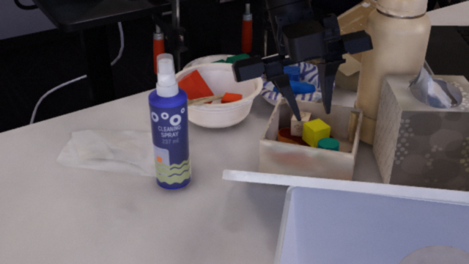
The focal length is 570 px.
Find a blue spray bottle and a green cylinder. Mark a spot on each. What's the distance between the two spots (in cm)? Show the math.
Blue spray bottle: at (165, 128), depth ≈ 73.8 cm
Green cylinder: at (333, 146), depth ≈ 77.6 cm
Offset in the image plane ≈ 22.5 cm
Depth offset = 77.6 - 73.8 = 3.8 cm
Total distance = √(offset in the image plane² + depth offset²) = √(22.5² + 3.8²) = 22.8 cm
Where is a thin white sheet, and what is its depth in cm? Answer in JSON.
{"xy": [121, 147], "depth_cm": 87.6}
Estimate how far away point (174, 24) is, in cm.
103.6
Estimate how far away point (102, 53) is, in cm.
196.4
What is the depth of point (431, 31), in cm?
125.5
